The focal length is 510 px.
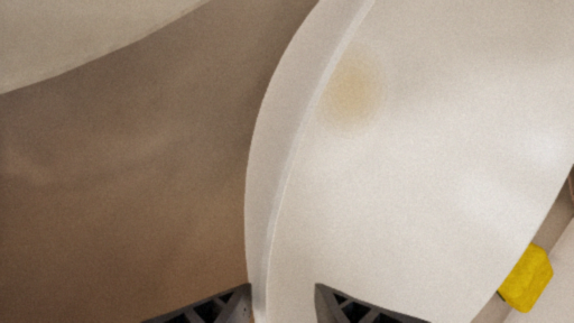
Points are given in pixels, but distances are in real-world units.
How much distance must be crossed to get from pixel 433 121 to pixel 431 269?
0.064m

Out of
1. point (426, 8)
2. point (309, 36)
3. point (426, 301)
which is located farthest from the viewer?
point (426, 301)

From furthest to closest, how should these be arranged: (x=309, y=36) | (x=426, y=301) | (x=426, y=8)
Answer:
(x=426, y=301)
(x=426, y=8)
(x=309, y=36)

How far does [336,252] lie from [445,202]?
0.060 meters

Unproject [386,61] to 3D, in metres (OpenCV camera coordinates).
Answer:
(0.039, -0.040, 0.201)

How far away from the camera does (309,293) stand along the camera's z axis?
18.1 centimetres

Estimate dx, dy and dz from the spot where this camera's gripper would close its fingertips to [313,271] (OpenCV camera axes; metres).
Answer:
(0.011, 0.011, 0.072)

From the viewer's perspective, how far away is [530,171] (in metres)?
0.223

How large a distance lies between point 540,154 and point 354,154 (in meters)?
0.082

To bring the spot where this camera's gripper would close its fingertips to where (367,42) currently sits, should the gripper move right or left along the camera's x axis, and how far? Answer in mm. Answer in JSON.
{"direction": "right", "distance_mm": 31}

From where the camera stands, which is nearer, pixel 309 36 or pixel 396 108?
pixel 309 36

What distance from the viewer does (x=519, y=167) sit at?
224mm

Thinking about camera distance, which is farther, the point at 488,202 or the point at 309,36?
the point at 488,202

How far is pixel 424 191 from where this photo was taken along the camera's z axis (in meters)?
0.227

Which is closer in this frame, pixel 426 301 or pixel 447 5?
pixel 447 5

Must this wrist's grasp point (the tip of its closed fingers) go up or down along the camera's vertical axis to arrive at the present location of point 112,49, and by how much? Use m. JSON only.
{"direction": "up", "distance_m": 0.043}

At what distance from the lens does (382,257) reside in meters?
0.215

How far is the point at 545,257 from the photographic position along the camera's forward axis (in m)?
0.418

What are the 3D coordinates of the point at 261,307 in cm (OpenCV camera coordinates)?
(-0.5, 3.2, 11.1)

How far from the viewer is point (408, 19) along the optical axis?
0.625 feet

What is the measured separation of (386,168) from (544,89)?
0.072m

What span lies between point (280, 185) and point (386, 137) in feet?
0.432

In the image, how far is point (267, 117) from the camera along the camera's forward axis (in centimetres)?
11.6

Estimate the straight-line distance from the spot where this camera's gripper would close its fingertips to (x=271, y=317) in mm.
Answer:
28

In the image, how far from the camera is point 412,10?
18.7 cm

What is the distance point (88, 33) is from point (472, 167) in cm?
20.0

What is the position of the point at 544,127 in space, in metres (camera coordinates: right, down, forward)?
(0.110, -0.015, 0.217)
